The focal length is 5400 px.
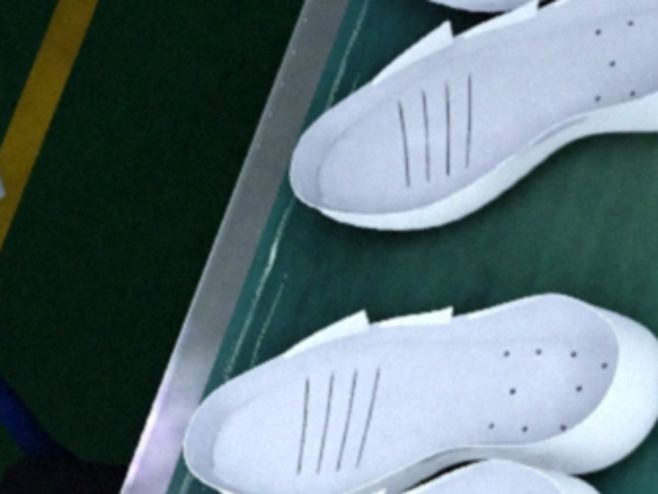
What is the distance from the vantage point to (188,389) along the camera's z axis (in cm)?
268.8

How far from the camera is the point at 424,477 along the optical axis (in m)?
2.578

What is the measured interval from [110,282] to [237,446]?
1.789 meters

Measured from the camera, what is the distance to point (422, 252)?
2650mm

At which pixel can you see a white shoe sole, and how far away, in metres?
[368,412], 2.608 metres

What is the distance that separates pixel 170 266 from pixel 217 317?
5.539 ft

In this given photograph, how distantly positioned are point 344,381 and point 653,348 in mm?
178

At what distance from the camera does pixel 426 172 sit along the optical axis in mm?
2659

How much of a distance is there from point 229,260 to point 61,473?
1.020 m

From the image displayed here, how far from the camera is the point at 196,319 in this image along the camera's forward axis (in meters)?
2.707

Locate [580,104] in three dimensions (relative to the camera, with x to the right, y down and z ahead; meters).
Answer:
(0.122, -0.069, 2.623)

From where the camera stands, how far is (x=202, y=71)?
4470 millimetres

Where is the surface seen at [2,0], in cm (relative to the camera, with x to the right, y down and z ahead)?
(-27.9, -21.1, 462.8)

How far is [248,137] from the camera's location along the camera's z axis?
4409 mm

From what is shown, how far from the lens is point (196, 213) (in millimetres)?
4399
